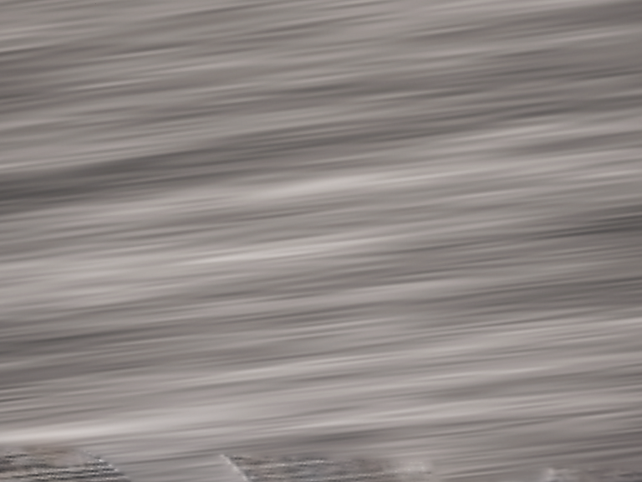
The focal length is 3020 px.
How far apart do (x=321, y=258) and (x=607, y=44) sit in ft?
0.372

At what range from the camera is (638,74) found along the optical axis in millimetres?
805

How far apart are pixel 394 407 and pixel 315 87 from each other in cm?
13.4

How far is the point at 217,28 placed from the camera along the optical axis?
0.797 metres

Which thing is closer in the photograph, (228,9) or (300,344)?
(228,9)

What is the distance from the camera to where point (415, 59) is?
803 mm

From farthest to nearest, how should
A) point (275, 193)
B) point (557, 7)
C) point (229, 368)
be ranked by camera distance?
point (229, 368) → point (275, 193) → point (557, 7)

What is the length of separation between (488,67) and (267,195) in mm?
78

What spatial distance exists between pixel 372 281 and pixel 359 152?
52 millimetres

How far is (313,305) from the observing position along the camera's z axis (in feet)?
2.870

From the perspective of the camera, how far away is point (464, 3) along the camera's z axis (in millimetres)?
788

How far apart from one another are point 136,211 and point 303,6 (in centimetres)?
9.1

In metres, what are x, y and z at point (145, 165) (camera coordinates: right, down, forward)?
(-0.048, -0.021, 0.834)

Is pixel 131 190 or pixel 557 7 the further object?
pixel 131 190

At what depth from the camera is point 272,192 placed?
2.760ft

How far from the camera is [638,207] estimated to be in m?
0.842

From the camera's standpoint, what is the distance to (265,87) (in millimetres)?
812

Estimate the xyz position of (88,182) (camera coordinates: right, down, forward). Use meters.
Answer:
(-0.065, -0.016, 0.840)

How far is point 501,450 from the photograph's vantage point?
0.920 metres

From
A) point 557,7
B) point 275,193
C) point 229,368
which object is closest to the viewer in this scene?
point 557,7

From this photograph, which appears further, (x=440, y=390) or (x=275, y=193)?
(x=440, y=390)

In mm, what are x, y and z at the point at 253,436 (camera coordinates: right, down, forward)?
(-20, 59, 918)

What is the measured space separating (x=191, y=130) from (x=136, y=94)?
2.0cm
